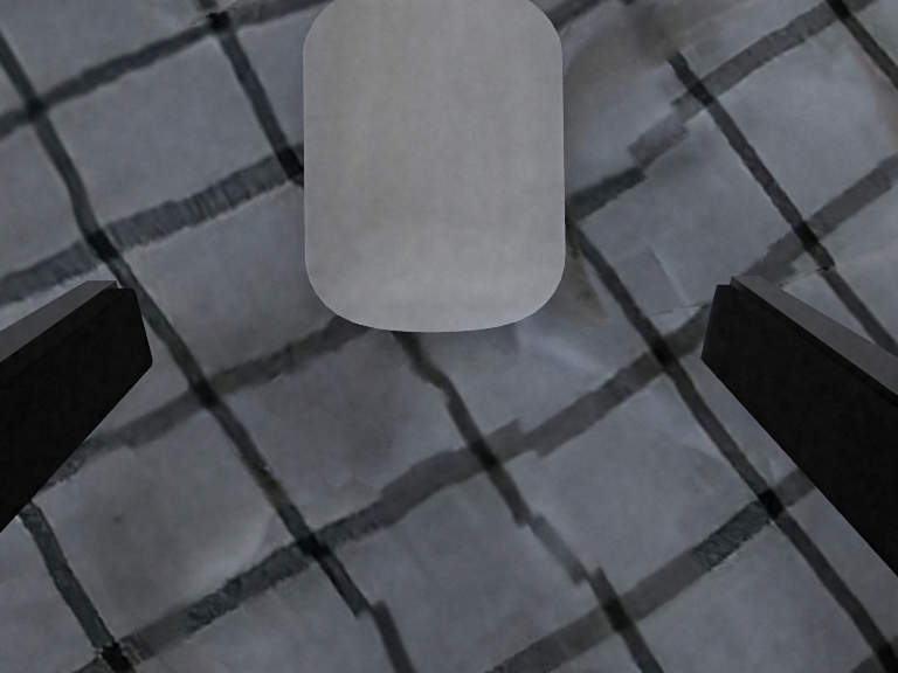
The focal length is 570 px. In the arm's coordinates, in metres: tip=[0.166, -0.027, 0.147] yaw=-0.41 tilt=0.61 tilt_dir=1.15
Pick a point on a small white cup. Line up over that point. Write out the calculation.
Small white cup: at (416, 116)
Going straight down, the gripper lands at: (428, 378)
Gap right in the picture ≈ -0.003 m
Gap up in the picture ≈ 0.047 m
Picture right, in the arm's axes = (cos(yaw), sin(yaw)) = (cos(-0.41), sin(-0.41)) = (0.917, -0.399)
Picture up, in the arm's axes = (-sin(yaw), cos(yaw)) = (0.399, 0.917)
Move = gap right · picture right + gap up · picture up = -0.003 · (0.917, -0.399) + 0.047 · (0.399, 0.917) = (0.016, 0.044) m
Goal = tip + move = (0.166, -0.027) + (0.016, 0.044) = (0.182, 0.017) m
Distance to move = √(0.016² + 0.044²) = 0.047 m
Lined up already (within 0.02 m)? 0.047 ≥ 0.02, so no
